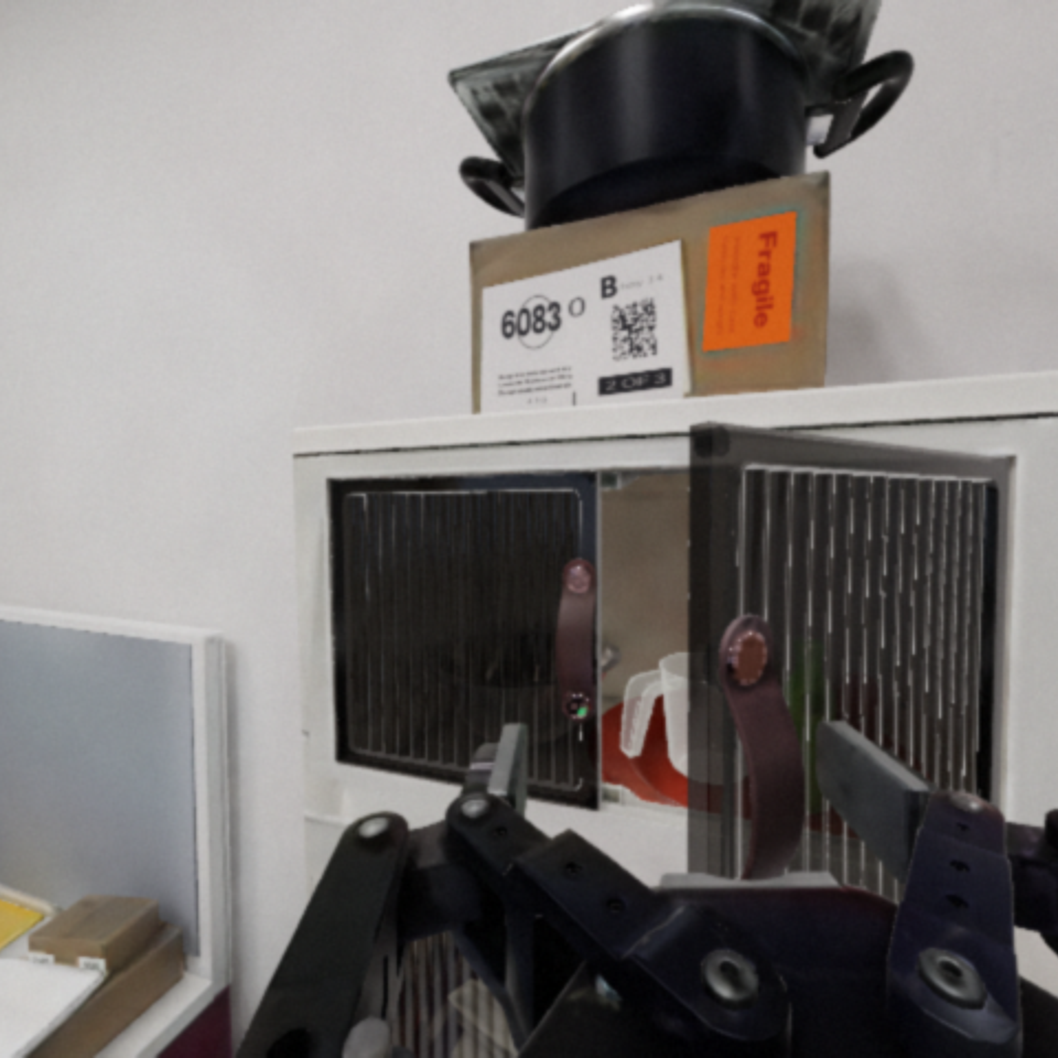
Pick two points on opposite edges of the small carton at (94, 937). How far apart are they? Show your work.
True span ≈ 11.6 cm
Edge pixels: (94, 894), (94, 969)
Apparent span = 969 − 894 = 75 px
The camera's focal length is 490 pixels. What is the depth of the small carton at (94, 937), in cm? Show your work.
Distance from the camera = focal length × true span ÷ apparent span = 490 × 11.6 ÷ 75 = 75.8 cm
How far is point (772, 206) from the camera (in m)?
0.315
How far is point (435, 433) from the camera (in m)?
0.316
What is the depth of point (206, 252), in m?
0.819
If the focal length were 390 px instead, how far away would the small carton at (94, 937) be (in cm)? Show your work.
Distance from the camera = focal length × true span ÷ apparent span = 390 × 11.6 ÷ 75 = 60.3 cm
